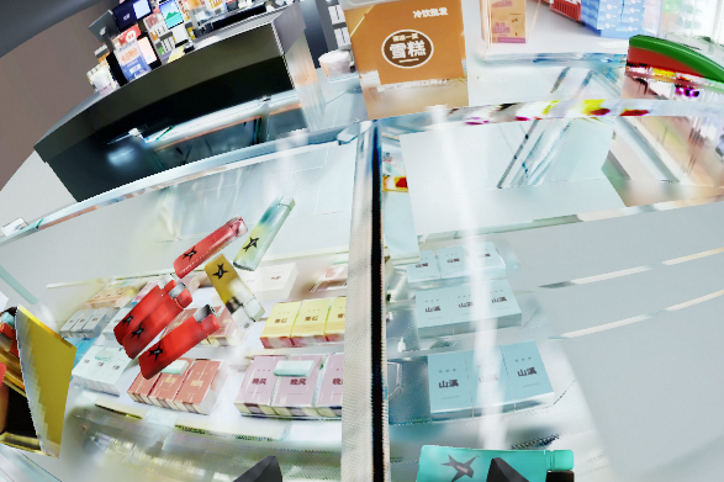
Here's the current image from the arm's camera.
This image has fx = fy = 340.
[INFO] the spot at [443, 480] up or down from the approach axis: Down.
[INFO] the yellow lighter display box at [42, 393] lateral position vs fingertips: 309 millimetres left.
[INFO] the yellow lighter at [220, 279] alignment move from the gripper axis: 134 millimetres left, 19 millimetres up.
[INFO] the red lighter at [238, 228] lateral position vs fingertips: 134 millimetres left.
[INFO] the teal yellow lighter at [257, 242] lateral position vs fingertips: 109 millimetres left.
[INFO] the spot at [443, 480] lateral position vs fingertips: 28 millimetres right.
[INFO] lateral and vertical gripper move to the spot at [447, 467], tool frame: 30 millimetres right, 40 millimetres down.
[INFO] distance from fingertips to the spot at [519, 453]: 83 millimetres.
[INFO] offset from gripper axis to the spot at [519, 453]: 67 millimetres right, 34 millimetres down.
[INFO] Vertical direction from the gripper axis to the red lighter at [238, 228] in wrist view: Up.
